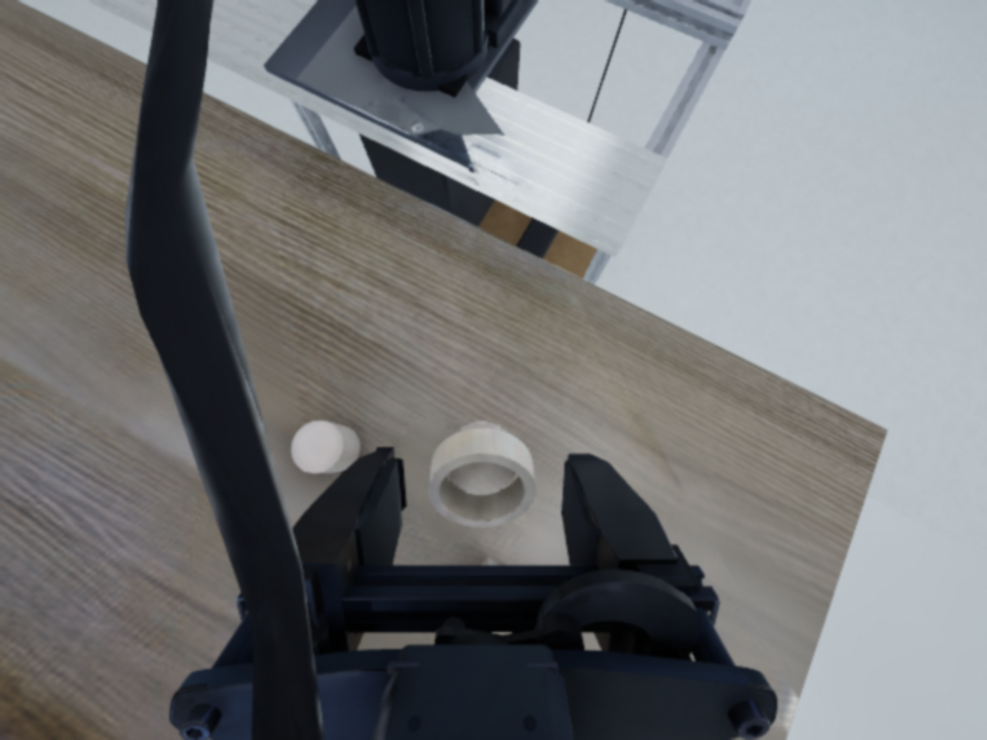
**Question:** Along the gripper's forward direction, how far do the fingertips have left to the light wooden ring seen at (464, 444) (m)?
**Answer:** 0.021 m.

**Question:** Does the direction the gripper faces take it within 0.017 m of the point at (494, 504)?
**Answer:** no

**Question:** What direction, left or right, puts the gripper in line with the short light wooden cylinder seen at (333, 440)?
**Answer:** Left!

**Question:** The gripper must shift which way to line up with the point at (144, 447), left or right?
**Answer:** From what I can see, left.

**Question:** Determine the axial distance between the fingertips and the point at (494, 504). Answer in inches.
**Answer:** About 1.2 in along the axis.

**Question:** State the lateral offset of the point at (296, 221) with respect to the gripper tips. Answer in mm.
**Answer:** Roughly 136 mm left for the point at (296, 221).

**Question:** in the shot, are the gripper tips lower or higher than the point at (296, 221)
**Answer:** In the shot, the gripper tips appear lower than the point at (296, 221).

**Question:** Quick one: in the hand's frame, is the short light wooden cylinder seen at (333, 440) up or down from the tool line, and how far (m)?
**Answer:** The gripper should go 0.033 m down.

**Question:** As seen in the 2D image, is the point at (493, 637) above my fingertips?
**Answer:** No.

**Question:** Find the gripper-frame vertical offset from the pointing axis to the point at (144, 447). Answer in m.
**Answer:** It's 0.051 m down.

